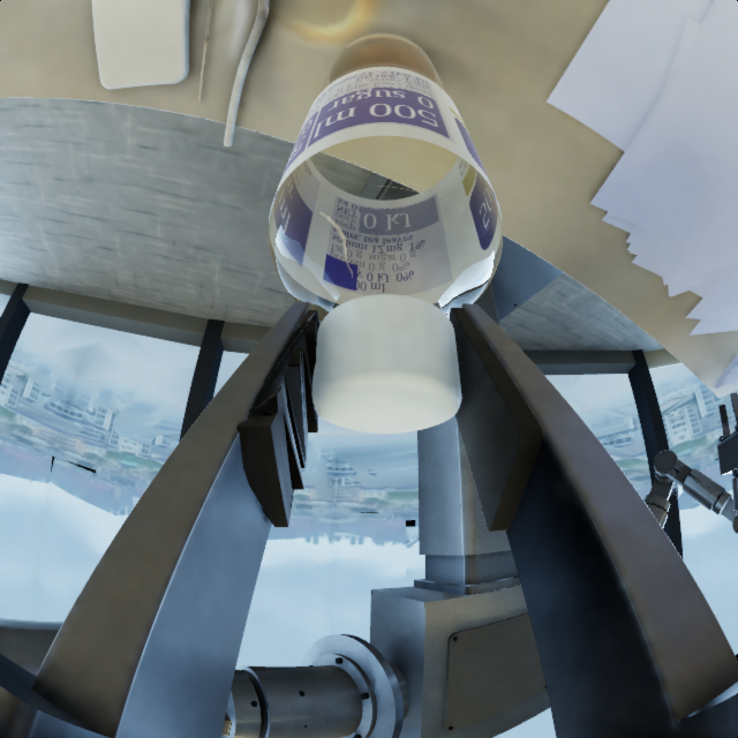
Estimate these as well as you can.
> How far away along the pointing direction is the white cord from the gripper fingertips?
0.162 m
> Sideways move to line up with the white cord, please.
0.088 m left
> Is the white cord higher or lower than the gripper's aim point in the wrist camera, and by what distance?
0.140 m up
